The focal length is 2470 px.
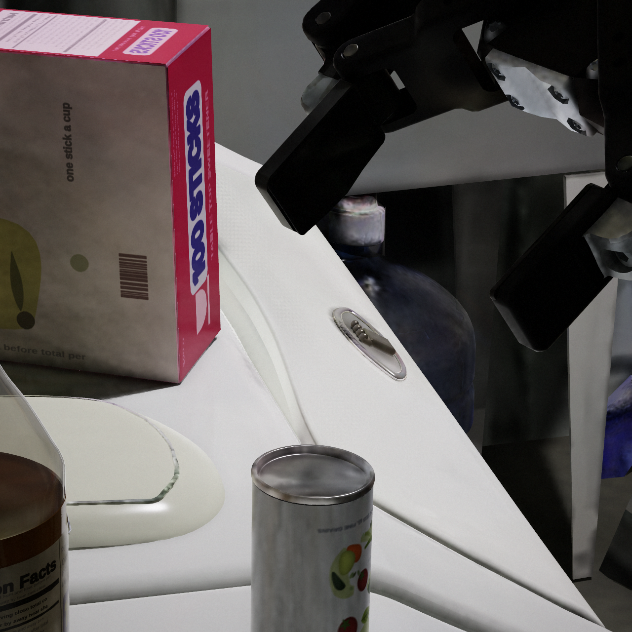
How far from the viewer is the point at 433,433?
1200mm

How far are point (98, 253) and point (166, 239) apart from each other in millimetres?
33

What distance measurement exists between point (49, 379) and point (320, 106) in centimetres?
47.6

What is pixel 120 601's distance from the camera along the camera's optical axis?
0.916 metres

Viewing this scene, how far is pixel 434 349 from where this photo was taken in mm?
2561

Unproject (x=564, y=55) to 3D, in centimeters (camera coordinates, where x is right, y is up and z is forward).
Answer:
(6.2, 6.5, 61.4)

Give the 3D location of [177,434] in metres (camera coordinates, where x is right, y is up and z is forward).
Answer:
(-0.058, -0.050, 1.035)

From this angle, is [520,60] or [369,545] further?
[369,545]

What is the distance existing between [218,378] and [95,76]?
0.149 m

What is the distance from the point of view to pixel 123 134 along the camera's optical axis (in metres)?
1.056

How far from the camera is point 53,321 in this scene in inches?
43.24

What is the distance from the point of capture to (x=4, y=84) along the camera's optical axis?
106.1 cm

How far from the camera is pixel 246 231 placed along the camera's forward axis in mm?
1388

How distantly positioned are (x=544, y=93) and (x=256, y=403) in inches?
19.07

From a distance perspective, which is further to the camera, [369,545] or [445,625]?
[445,625]

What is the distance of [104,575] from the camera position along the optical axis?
0.932 metres

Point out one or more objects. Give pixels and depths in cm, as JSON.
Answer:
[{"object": "white salt canister", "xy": [290, 538], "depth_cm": 79.8}]
